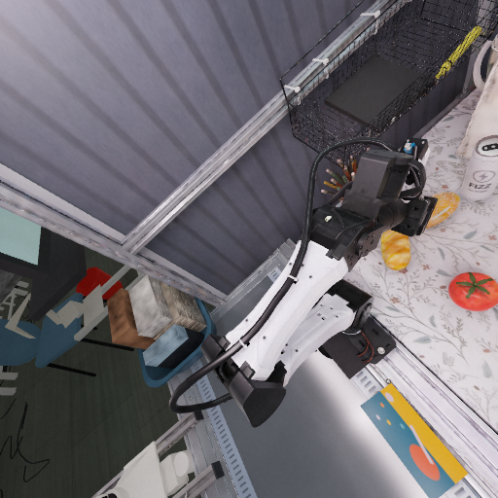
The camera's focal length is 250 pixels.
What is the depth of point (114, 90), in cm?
35.7
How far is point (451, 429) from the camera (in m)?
0.439
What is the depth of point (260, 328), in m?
0.290
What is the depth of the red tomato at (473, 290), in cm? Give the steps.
Actual span ≈ 7.2 cm
Edges: (473, 272), (473, 311)
Span in the image = 311 - 272 = 39 px
Distance from the camera = focal length × actual span / span in the image = 250 × 7.2 / 39 = 46.2 cm
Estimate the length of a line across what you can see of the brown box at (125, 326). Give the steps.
Actual span ≈ 17.4 cm
Edges: (109, 297), (137, 348)
Span in the image = √((137 - 109)² + (348 - 297)²) = 58 px
